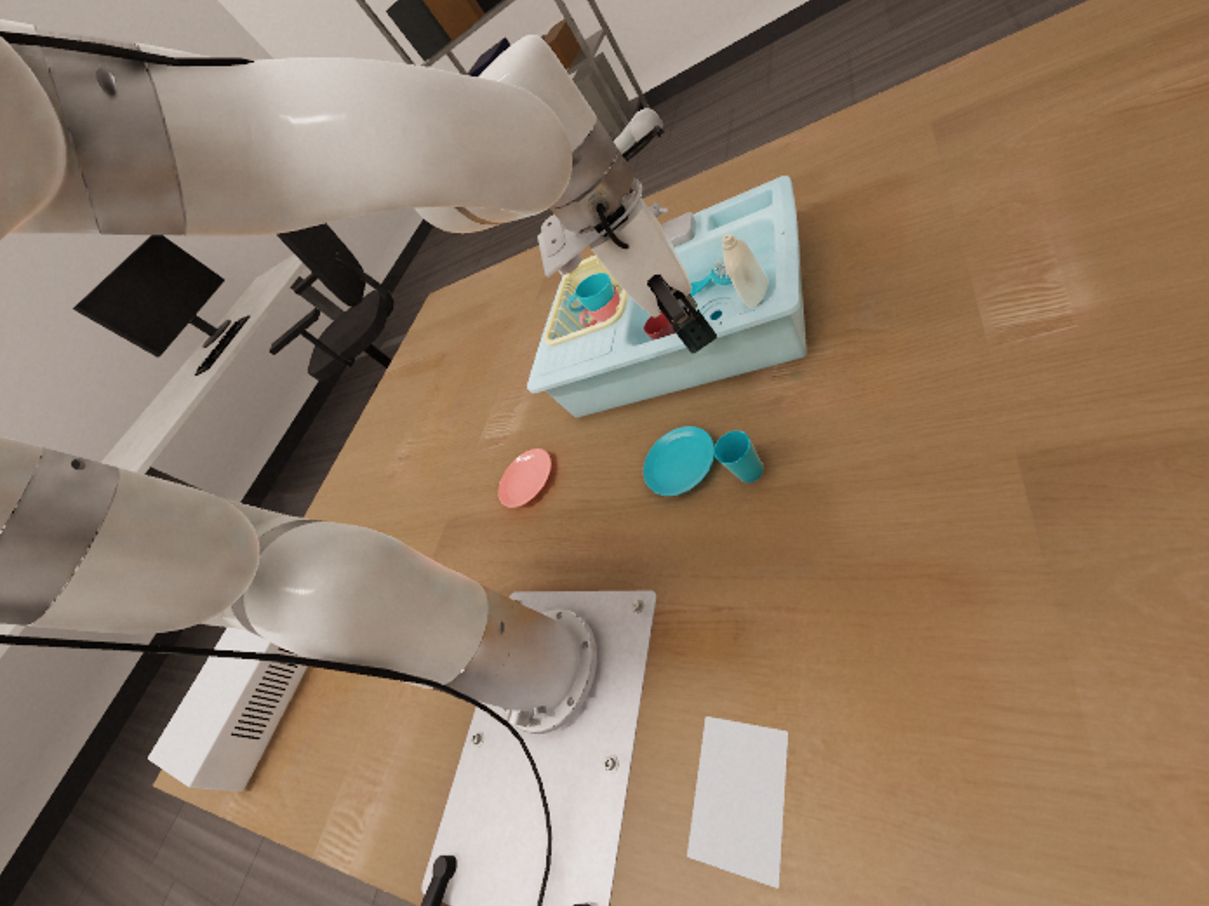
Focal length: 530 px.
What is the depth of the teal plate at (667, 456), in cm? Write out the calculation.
Physical size ≈ 9.8 cm
Edges: (650, 489), (707, 433)
Size in pixels = sqrt((707 - 650)^2 + (489 - 433)^2) = 80 px
Depth = focal length * physical size / size in pixels = 530 * 9.8 / 80 = 64.9 cm
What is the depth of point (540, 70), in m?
0.383
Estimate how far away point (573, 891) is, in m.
0.458
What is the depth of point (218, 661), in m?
0.822
